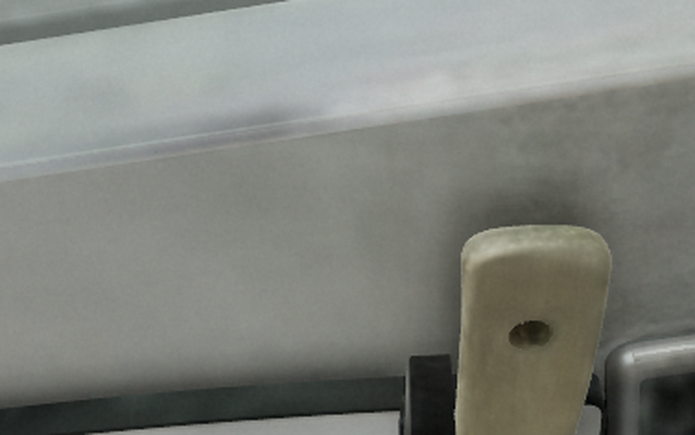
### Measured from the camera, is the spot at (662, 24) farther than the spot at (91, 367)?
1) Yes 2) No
2

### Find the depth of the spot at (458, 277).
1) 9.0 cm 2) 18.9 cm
2

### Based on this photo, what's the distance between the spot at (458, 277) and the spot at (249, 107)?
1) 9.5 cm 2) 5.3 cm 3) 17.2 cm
2

